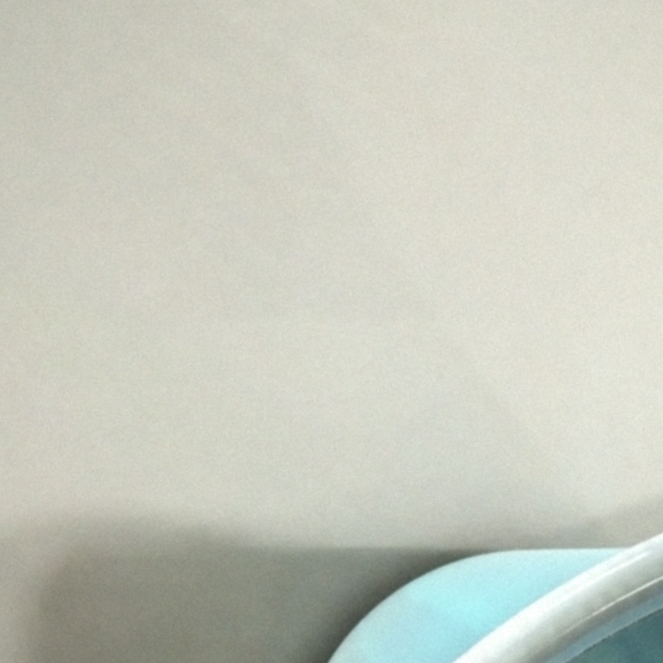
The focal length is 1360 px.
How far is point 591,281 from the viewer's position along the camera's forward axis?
0.198 meters

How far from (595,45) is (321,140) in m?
0.043

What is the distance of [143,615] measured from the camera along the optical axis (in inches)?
7.46

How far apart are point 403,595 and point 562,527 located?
0.031m

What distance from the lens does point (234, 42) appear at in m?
0.196

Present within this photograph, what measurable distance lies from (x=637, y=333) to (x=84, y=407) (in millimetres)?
80

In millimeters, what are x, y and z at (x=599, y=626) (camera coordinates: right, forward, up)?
(15, 77, -17)

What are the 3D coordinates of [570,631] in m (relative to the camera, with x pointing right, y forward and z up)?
(0.014, 0.076, -0.017)

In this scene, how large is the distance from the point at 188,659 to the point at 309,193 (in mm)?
68

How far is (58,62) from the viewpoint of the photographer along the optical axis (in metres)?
0.193

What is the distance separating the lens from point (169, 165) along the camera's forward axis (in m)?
0.194

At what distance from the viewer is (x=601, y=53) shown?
0.658 feet

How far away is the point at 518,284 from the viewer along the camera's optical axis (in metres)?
0.197

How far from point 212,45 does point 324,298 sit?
3.9cm

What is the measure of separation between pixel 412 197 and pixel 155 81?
39mm

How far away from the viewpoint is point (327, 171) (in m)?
0.196

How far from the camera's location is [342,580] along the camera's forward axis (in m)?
0.192

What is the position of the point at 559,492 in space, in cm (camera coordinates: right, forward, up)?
(3.3, 19.6, -2.3)
